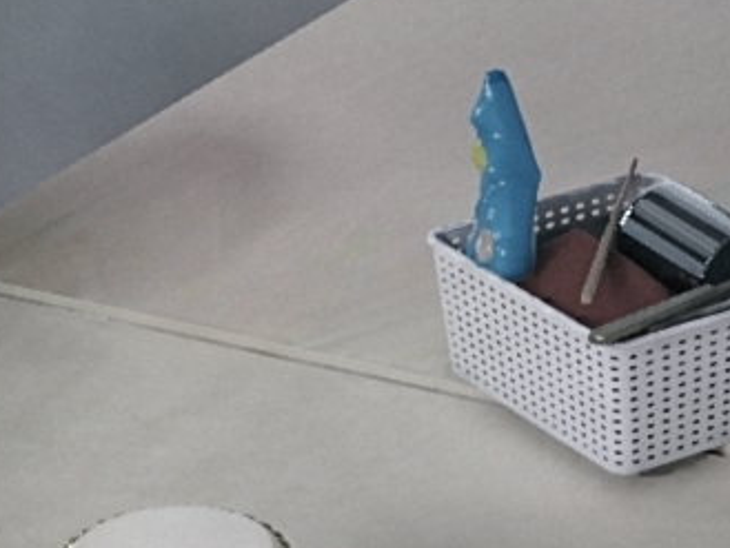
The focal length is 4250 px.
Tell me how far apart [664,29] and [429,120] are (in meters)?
0.243

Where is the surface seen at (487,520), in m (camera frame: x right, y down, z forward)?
(0.070, 0.142, 2.443)

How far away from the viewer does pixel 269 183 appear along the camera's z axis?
2901mm

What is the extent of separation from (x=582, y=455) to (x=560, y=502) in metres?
0.062

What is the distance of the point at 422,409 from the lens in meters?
2.583

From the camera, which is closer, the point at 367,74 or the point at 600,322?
the point at 600,322

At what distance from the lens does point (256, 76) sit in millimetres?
3088

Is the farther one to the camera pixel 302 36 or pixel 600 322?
pixel 302 36

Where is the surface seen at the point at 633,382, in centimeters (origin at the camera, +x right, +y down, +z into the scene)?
(15.4, 6.3, 244.1)

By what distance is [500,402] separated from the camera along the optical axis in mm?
2583

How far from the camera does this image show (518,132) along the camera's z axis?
2.548m

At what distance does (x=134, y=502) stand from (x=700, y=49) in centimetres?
78.6

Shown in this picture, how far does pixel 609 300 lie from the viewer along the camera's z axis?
2.489m

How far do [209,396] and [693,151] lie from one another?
0.474m

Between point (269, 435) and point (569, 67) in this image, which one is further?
point (569, 67)

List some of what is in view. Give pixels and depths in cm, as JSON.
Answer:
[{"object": "blue snack bag", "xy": [500, 211], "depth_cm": 252.4}, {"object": "white basket", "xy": [447, 236], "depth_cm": 259.2}]

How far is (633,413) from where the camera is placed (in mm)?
2451

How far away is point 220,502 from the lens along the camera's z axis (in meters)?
2.478
